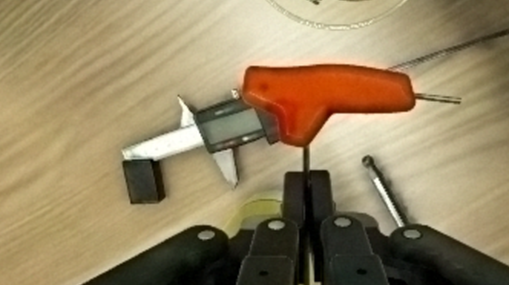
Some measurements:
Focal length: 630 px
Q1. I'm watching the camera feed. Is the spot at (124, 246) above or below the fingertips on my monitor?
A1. Below

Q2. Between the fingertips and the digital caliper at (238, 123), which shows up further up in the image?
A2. The digital caliper at (238, 123)

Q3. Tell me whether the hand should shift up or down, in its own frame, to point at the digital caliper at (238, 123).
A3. Down

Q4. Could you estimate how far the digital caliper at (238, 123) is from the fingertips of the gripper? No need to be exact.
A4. About 20 cm

